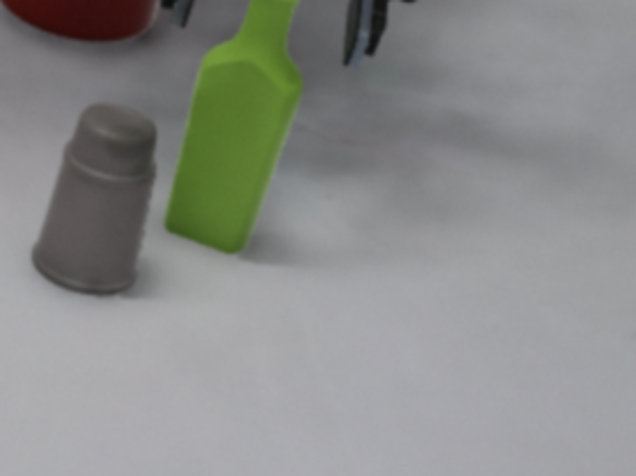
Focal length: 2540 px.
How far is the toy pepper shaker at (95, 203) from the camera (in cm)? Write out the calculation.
Actual span ~ 7.8 cm
Endpoints: (79, 293), (114, 102)
Apparent span = sqrt((114 - 79)**2 + (293 - 102)**2) = 194 px
Depth = focal length * actual span / apparent span = 2540 * 7.8 / 194 = 102.1 cm
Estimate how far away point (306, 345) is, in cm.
102.2
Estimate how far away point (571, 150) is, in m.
1.237
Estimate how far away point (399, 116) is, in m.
1.225
